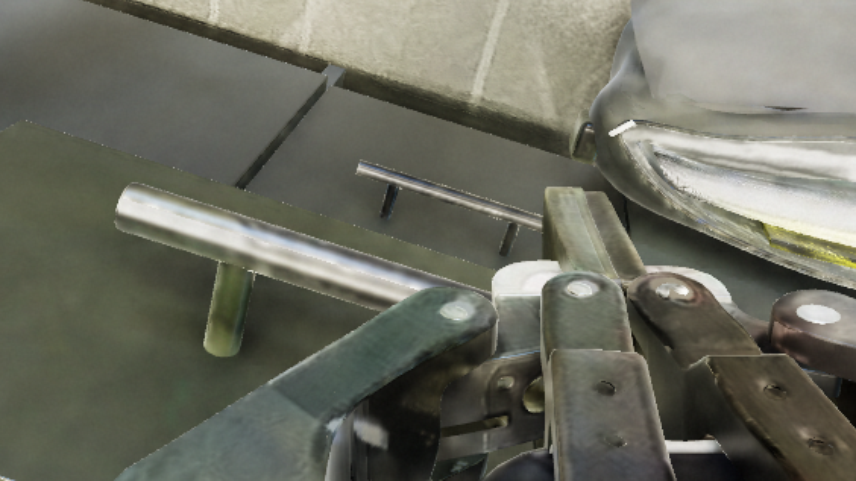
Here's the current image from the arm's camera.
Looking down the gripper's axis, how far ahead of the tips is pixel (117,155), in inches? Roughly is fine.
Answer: 5 inches.
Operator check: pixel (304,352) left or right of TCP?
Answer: Left.
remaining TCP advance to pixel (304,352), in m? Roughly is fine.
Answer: 0.04 metres.
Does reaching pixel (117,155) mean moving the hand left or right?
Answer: Left.
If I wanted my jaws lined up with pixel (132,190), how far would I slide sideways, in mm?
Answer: Left 95 millimetres.
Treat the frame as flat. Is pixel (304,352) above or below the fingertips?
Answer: In the frame, pixel (304,352) is below the fingertips.
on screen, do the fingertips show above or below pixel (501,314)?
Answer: In the picture, the fingertips are above pixel (501,314).
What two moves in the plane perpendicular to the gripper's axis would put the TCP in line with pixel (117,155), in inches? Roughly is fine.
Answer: Left 5 inches, down 1 inch.
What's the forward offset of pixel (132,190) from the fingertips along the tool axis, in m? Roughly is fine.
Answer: 0.03 metres.
